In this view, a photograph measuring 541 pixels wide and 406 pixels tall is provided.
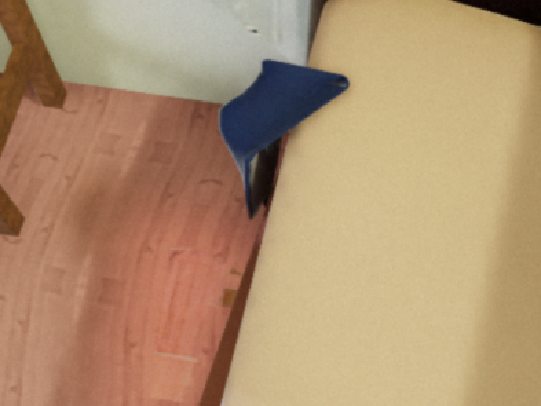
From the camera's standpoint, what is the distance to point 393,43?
901 mm

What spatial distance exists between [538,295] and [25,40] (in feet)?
3.252

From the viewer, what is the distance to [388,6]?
0.928m

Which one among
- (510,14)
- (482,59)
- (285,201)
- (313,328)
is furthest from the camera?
(510,14)

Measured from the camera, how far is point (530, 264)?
30.82 inches

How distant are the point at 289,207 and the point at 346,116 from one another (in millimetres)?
131

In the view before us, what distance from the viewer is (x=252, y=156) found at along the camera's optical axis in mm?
834

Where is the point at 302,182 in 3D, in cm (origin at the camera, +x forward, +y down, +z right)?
(82.4, -2.3, 3.5)

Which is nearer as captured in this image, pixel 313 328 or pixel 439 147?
pixel 313 328

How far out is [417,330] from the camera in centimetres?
75.4

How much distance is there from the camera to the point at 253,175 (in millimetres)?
902

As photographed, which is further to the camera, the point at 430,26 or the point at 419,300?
the point at 430,26

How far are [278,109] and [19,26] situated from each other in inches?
25.92

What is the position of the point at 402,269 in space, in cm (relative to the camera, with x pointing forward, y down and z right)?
(78.1, 6.9, 13.7)

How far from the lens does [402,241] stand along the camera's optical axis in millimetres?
794

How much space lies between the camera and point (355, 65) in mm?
888

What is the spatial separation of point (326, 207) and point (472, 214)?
0.156 m
